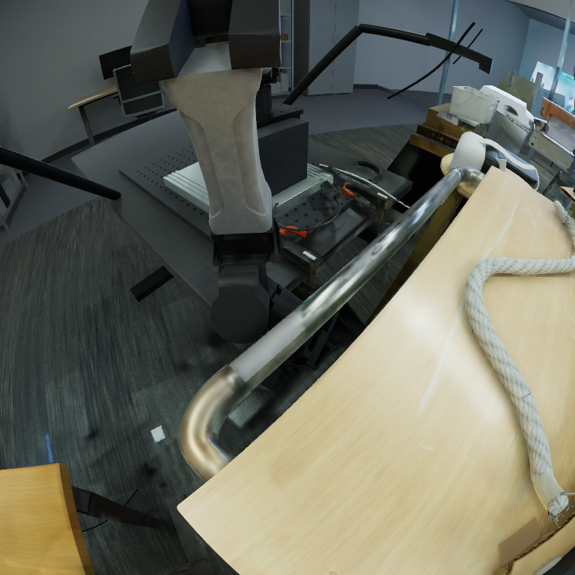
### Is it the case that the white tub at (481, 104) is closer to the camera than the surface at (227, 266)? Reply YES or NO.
NO

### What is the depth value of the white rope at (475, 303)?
About 22.0 centimeters.

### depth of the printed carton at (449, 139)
Maybe 100.6 centimeters.

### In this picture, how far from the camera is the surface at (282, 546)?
I'd estimate 12.6 centimeters.

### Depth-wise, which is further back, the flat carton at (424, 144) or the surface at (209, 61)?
The flat carton at (424, 144) lies farther out.

